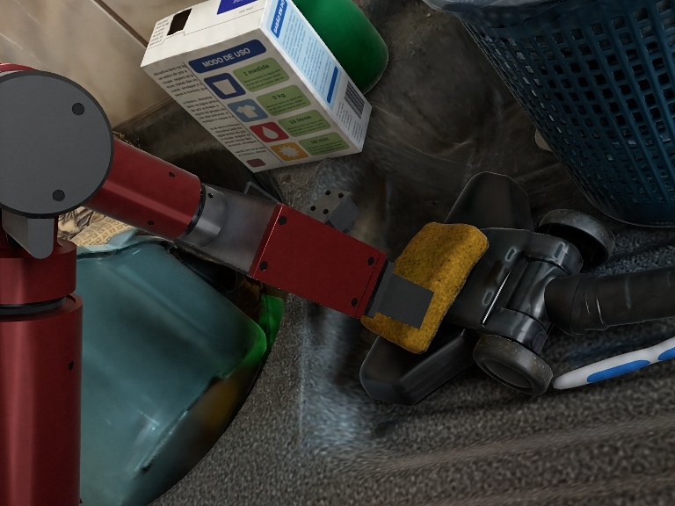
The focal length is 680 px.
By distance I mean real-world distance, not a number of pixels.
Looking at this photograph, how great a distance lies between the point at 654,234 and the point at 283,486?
0.342 m

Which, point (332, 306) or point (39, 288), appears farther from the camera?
point (332, 306)

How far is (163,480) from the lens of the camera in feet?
2.269

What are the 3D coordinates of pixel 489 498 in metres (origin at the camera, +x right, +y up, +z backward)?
(0.092, -0.149, -0.414)

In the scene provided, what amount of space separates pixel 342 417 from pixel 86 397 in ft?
0.734

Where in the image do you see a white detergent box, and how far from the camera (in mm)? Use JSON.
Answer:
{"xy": [194, 50], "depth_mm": 568}

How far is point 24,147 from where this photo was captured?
26.1 cm

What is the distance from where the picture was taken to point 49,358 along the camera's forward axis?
31.8cm

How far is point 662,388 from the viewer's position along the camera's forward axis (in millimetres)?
446

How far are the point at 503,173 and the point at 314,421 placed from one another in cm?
30.4

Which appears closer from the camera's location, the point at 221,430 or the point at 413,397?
the point at 413,397

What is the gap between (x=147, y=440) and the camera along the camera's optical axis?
59.0 cm

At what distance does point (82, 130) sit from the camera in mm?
272

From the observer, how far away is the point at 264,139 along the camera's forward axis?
2.166ft

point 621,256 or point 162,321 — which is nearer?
point 621,256

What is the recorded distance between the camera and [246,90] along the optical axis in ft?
1.957

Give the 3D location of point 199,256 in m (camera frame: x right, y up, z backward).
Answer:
(-0.176, -0.004, -0.866)

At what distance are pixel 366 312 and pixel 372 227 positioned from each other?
10.15 inches
